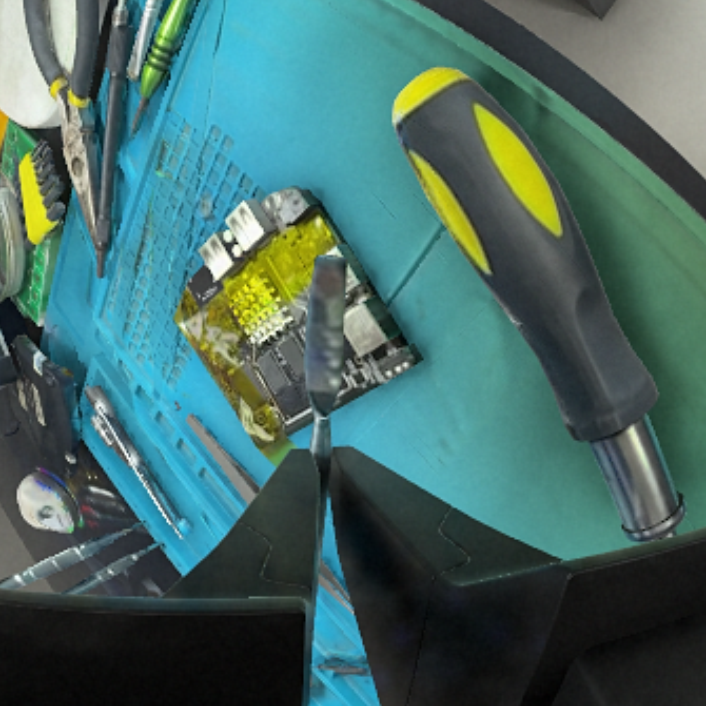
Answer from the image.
Judging from the image, how far is the metal spudger at [327, 306] from the white computer mouse at [53, 508]? Give it in mm.
Answer: 383
Which of the point at [443, 38] and the green precision screwdriver at [171, 38] is at the front, depth-wise?
Answer: point at [443, 38]
Checking: how far is the metal spudger at [327, 306] from my camera right now? Give it in mm.
Answer: 86
is the point at [544, 595] behind the white computer mouse at [53, 508] depth-wise
True or false?
Answer: False.
Along the viewing direction, how far away is the point at [608, 515]? Give it in mm.
Answer: 161
Guess how far the point at [355, 123] is from the lens. Give it in mm.
Answer: 170
How much extra distance from the camera does the point at [319, 355] have compared with the point at [704, 620]? Give it in mm.
Answer: 50
